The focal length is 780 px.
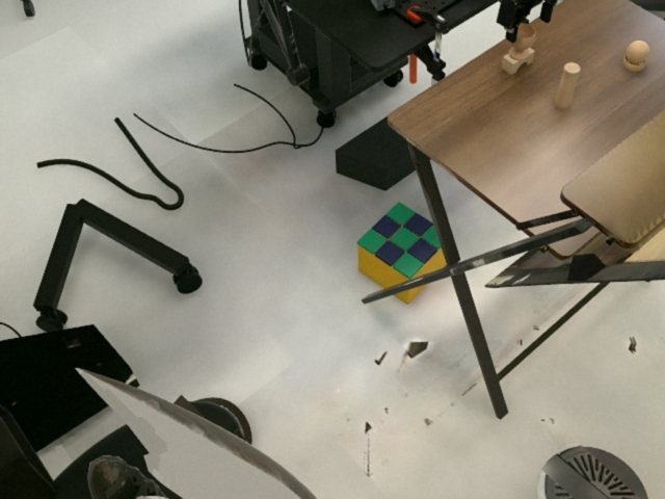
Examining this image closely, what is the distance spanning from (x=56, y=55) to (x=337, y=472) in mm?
1790

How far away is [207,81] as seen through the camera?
2.618 meters

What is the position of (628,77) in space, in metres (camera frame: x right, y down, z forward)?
(0.587, -0.341, 1.547)

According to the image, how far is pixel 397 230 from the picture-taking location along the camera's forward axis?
80.88 inches

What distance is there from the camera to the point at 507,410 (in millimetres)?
1872

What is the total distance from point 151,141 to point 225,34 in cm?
54.7

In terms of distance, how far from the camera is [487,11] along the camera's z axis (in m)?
2.776

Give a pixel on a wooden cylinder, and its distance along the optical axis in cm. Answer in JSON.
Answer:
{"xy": [570, 68], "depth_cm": 143.7}

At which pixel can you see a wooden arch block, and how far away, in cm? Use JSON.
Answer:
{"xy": [510, 63], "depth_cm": 154.5}

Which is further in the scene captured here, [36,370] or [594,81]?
[36,370]

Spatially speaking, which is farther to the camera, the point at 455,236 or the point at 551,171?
the point at 455,236

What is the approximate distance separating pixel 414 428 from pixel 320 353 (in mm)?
307

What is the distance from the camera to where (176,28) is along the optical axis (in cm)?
278.6

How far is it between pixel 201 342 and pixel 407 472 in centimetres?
62.8

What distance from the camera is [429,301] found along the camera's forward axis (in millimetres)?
2082

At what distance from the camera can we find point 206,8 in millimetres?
2846

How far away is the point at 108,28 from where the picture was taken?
2.801m

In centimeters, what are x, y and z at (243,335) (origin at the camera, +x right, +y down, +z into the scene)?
(-23.3, 22.5, 204.3)

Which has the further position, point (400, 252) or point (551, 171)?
point (400, 252)
